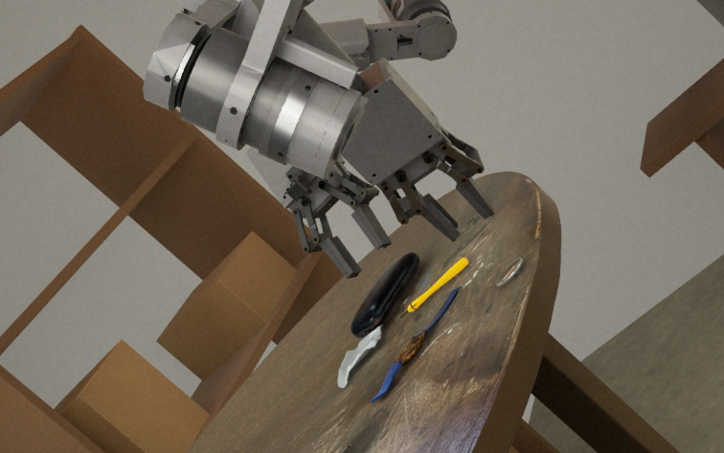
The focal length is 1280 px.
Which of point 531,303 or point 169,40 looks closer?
point 169,40

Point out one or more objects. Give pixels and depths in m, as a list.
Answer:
- white tissue [355, 358]: 1.493 m
- yellow screwdriver [455, 269]: 1.431 m
- shallow round disc [509, 273]: 1.240 m
- glossy black case [363, 322]: 1.539 m
- watch [409, 355]: 1.310 m

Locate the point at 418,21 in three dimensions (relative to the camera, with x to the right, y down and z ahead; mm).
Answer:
(76, -278, 1731)

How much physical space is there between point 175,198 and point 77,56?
42.9 cm

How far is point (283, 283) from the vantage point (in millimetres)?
3047

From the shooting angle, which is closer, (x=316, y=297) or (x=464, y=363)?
(x=464, y=363)

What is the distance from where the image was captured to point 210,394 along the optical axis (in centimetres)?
282.6

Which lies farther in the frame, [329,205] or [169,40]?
[329,205]

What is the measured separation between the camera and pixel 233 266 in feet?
9.710

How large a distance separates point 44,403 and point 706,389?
5.470ft

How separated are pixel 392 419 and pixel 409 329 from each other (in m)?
0.230

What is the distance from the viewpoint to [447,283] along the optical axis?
1.446 m

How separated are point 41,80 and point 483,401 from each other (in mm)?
2210

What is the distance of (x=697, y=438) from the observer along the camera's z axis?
3.013m

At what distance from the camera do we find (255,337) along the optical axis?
2.897 metres

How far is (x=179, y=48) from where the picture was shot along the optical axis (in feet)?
2.809

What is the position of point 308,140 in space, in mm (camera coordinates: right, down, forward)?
(-36, -58, 854)

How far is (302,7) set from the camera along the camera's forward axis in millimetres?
1151
